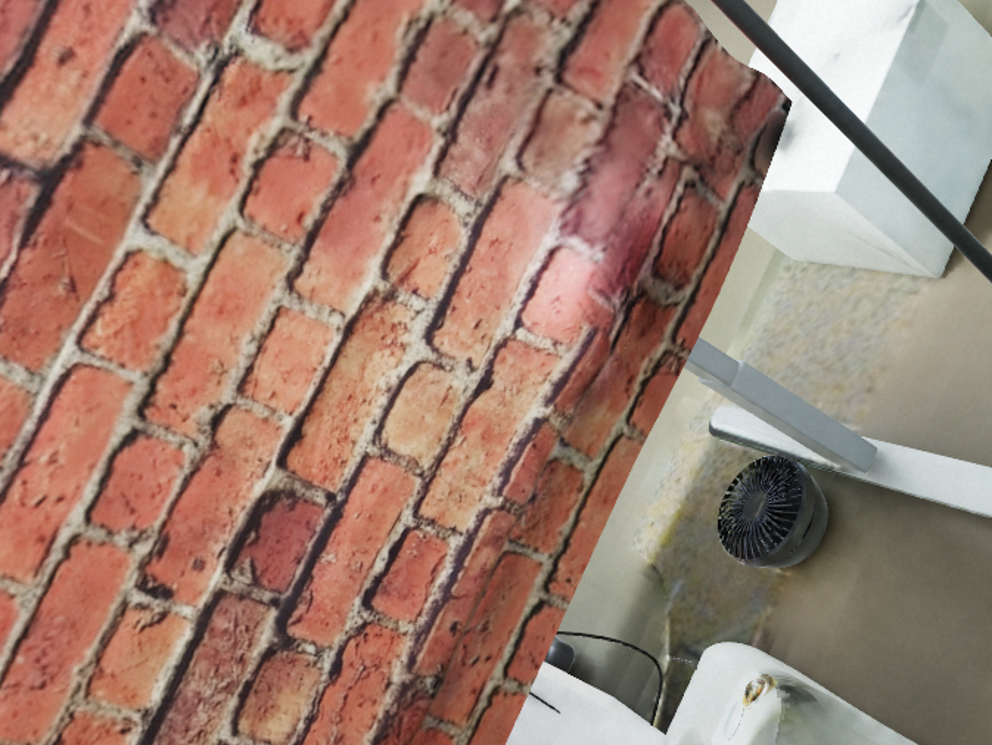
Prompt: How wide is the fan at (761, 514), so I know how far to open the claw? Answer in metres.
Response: 0.20 meters

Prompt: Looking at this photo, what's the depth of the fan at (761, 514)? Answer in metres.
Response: 1.73 meters

